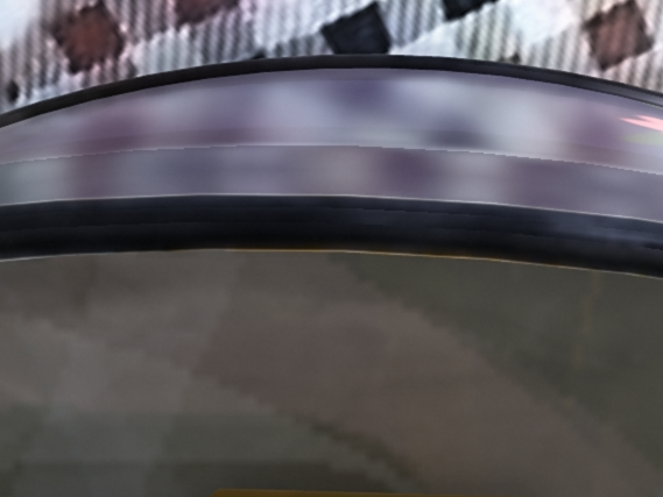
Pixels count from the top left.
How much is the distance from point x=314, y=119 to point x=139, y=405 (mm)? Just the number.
61
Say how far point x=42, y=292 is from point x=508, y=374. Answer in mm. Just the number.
57
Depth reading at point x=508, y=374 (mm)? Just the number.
112
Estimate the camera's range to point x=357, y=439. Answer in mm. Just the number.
116
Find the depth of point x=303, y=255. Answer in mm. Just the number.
109
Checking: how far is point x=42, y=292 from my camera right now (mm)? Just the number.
114
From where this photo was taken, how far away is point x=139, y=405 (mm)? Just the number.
117
